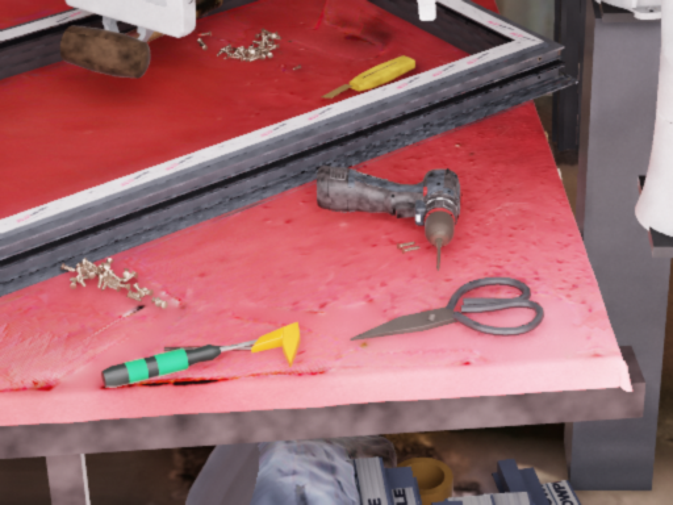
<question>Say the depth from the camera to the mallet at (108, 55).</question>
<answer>8.3 feet.</answer>
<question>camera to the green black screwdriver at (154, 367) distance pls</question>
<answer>6.7 feet.</answer>
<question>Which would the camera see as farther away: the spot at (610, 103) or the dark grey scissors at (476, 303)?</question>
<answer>The spot at (610, 103).</answer>
